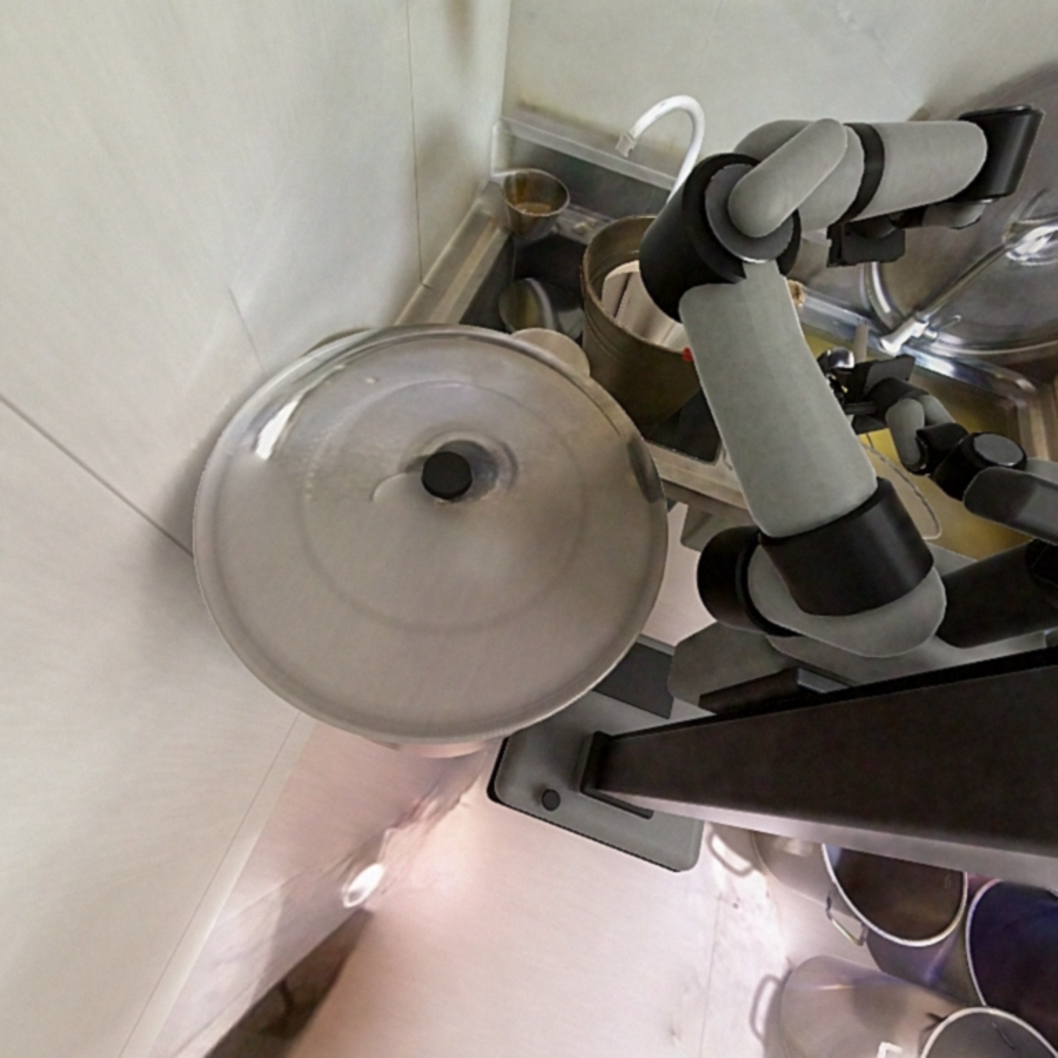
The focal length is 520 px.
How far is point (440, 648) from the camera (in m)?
0.448
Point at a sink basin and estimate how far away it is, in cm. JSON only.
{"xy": [1004, 401], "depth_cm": 102.2}
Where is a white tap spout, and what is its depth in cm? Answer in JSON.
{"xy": [682, 101], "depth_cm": 75.5}
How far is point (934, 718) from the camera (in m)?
0.350
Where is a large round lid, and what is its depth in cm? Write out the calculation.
Location: (495, 489)
Opposite edges: (192, 533), (668, 533)
Apparent size = 668 − 192 = 476 px
Physical size ≈ 45.3 cm
Depth = focal length × physical size / apparent size = 520 × 45.3 / 476 = 49.5 cm
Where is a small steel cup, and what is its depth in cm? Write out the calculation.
Location: (536, 196)
Opposite edges: (501, 183), (556, 219)
Apparent size = √((556 − 501)² + (219 − 183)²) = 66 px
Physical size ≈ 12.1 cm
Depth = focal length × physical size / apparent size = 520 × 12.1 / 66 = 95.3 cm
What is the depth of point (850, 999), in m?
1.031
